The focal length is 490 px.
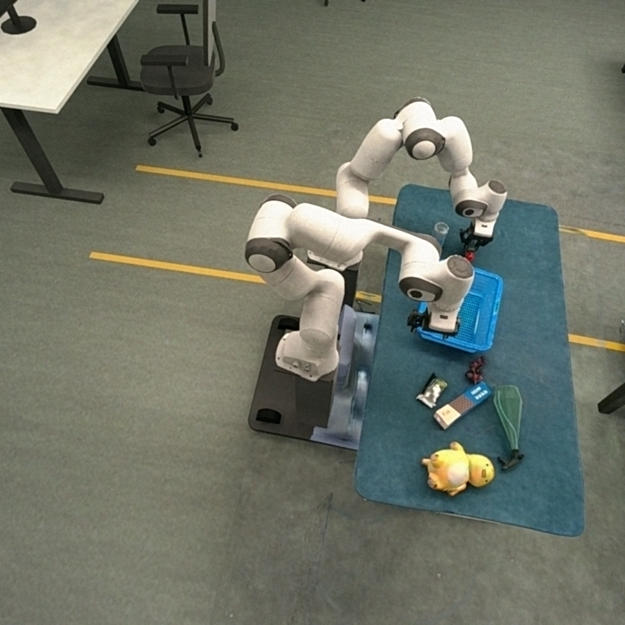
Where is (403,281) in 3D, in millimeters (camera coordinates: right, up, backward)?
(231, 78, -1245)

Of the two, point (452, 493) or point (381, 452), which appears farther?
point (381, 452)

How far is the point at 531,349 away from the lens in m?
1.81

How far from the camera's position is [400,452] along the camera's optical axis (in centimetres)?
159.2

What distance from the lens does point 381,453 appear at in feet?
5.22

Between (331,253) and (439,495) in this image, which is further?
(439,495)

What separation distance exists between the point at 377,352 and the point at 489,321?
41.5 centimetres

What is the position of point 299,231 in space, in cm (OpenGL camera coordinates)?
(-3.1, 19.0, -116.0)

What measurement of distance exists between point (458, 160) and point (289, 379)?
1.33 m

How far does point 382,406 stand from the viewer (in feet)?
5.50

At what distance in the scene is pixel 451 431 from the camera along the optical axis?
1.63 meters

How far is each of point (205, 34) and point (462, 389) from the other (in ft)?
7.87

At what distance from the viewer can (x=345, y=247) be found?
3.852 feet

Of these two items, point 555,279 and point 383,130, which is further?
point 555,279

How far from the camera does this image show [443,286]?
1.22 m

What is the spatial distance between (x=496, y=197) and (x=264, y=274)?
3.041ft

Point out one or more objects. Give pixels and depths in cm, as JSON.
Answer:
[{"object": "blue basket", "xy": [495, 289], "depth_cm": 185.1}, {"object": "yellow toy", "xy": [478, 473], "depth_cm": 148.4}, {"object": "wafer box", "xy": [479, 395], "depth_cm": 166.1}, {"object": "green spray bottle", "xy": [509, 411], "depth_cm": 160.6}]

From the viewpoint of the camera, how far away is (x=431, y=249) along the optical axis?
1.27 meters
